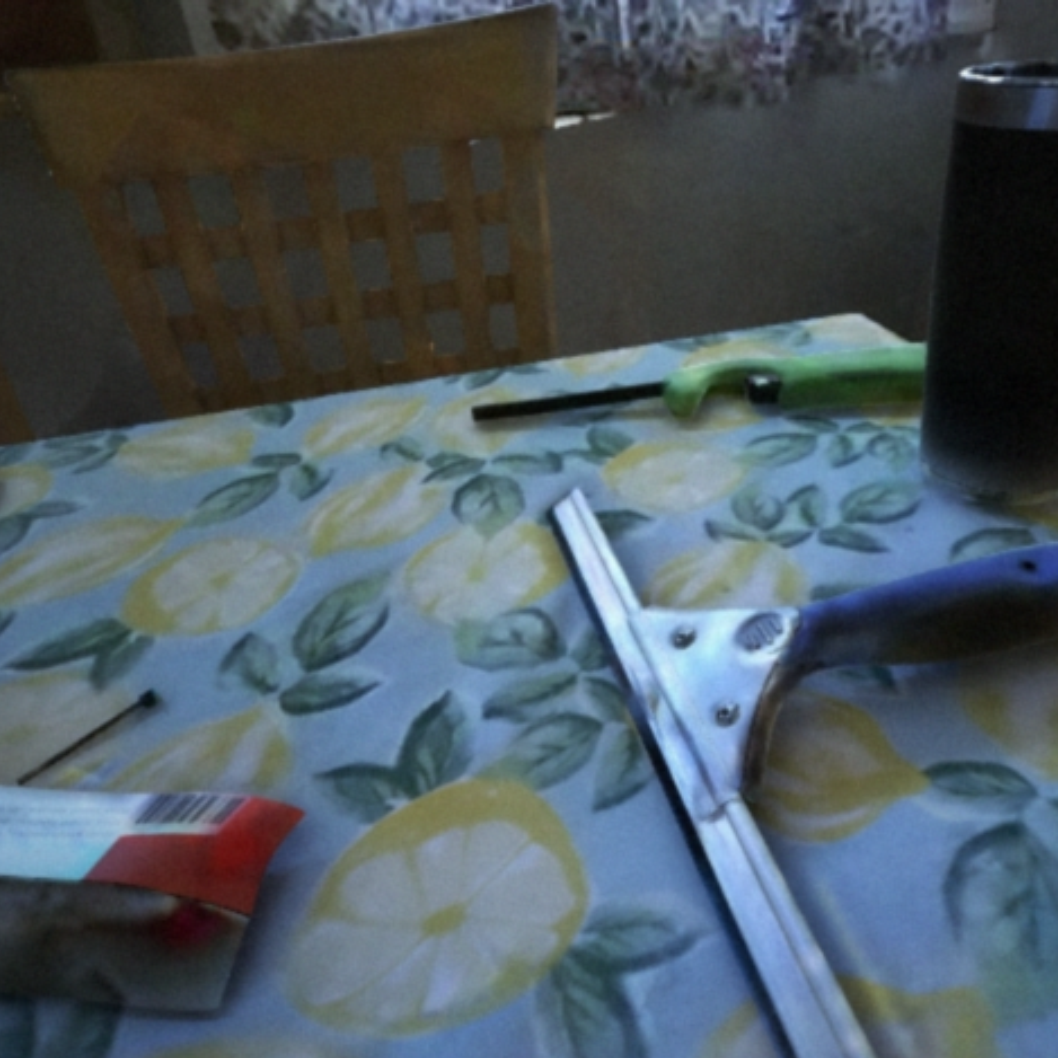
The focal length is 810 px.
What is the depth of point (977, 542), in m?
0.349
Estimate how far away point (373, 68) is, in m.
0.659
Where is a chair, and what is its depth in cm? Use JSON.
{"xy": [116, 127], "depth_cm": 65.1}
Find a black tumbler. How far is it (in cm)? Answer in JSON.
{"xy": [1011, 348], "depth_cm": 32.6}
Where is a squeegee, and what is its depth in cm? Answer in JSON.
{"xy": [700, 671], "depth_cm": 26.7}
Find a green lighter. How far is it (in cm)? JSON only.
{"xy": [860, 368], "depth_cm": 47.2}
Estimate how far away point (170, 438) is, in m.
0.496
